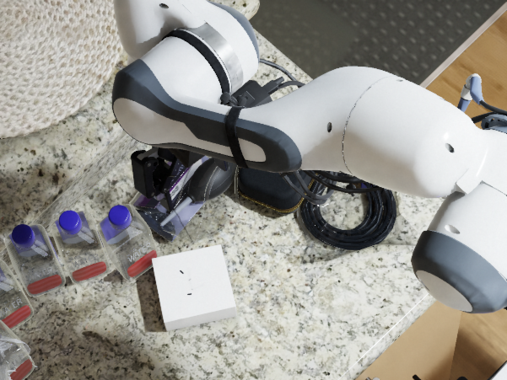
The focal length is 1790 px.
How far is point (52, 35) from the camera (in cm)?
262.6
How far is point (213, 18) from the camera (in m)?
1.972
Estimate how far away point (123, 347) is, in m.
2.592
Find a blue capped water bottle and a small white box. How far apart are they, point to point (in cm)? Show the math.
Blue capped water bottle: at (40, 273), depth ≈ 254.6 cm
Small white box: at (198, 280), depth ≈ 255.7 cm
Gap across the image ≈ 22.6 cm
Depth gap = 255.7 − 254.6 = 1.1 cm
Total distance = √(gap across the image² + depth gap²) = √(22.6² + 1.1²) = 22.6 cm
